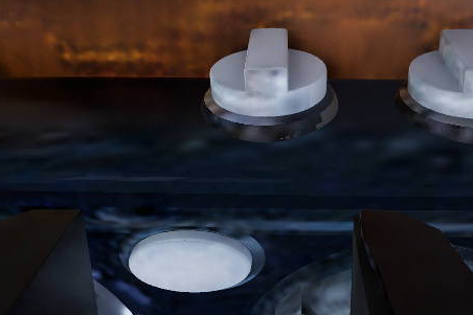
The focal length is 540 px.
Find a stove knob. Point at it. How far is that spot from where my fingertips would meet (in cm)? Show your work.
Where the fingertips would meet: at (222, 264), depth ≈ 8.8 cm
Stove knob: at (257, 79), depth ≈ 11.9 cm
Forward = object depth - fingertip depth = 11.9 - 8.8 = 3.1 cm
Right of the fingertips ≈ 0.4 cm
Down from the fingertips ≈ -3.2 cm
Straight-line distance = sqrt(forward^2 + right^2 + down^2) = sqrt(3.1^2 + 0.4^2 + (-3.2)^2) = 4.5 cm
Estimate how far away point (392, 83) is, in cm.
14.8
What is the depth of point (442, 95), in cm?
12.2
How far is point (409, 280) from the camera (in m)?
0.066
